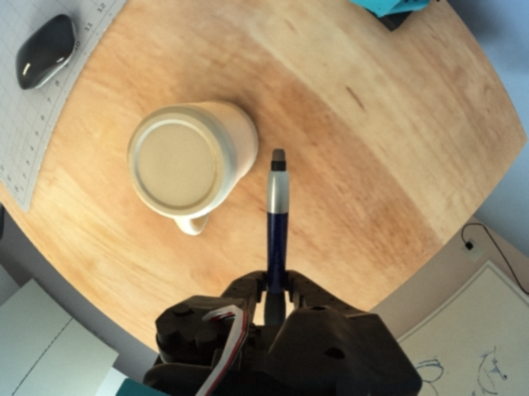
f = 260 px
How far forward until the jaws are level with the black computer mouse?
1) 0.02 m
2) 0.03 m
3) 0.04 m
4) 0.06 m
4)
How much should the claw move across and up or down to aim at the mug?
1) 0.03 m to the left and 0.07 m down
2) 0.03 m to the left and 0.07 m up
3) 0.03 m to the right and 0.07 m up
4) 0.03 m to the right and 0.07 m down
2)
How far must I translate sideways so my jaws align with the black computer mouse?
1) 0.24 m to the left
2) 0.24 m to the right
1)
